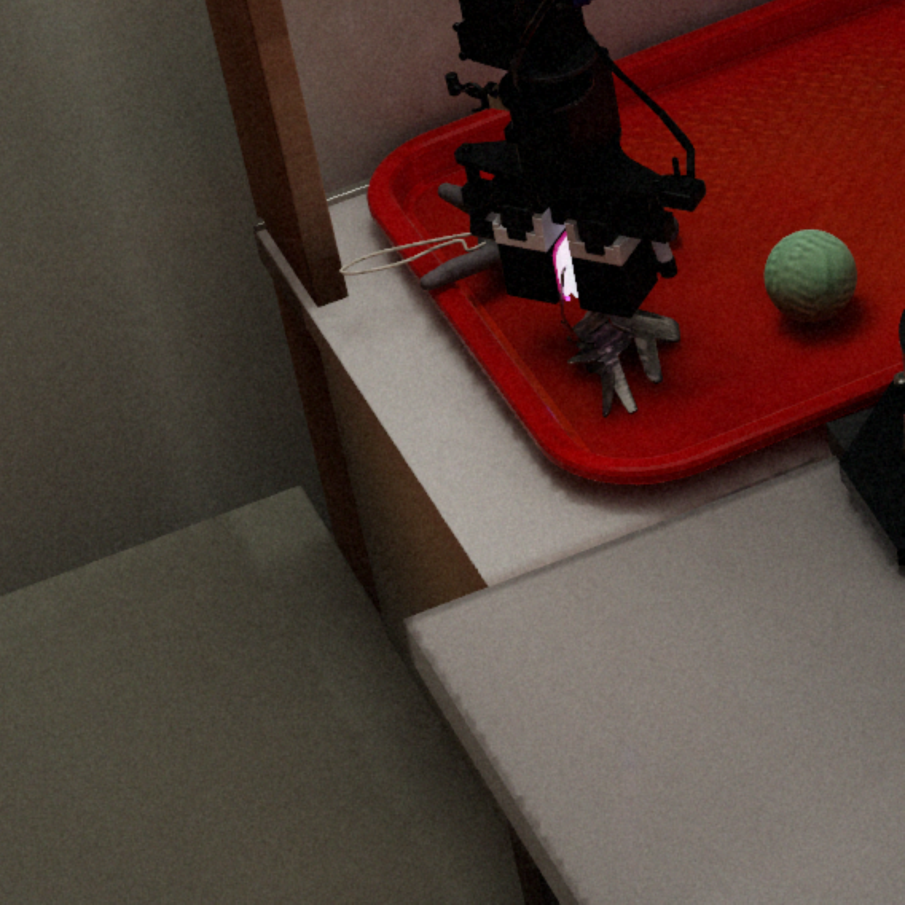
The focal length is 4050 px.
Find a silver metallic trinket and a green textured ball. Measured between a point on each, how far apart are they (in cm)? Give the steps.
Silver metallic trinket: pixel (607, 344), depth ≈ 181.4 cm
Green textured ball: pixel (818, 278), depth ≈ 178.7 cm
Difference in the image plane ≈ 9.6 cm
Depth difference = 181.4 - 178.7 = 2.7 cm
Distance = sqrt(difference in the image plane^2 + depth difference^2) = sqrt(9.6^2 + 2.7^2) = 10.0 cm
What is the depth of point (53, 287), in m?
2.112
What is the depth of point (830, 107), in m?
1.949
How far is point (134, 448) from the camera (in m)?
2.184
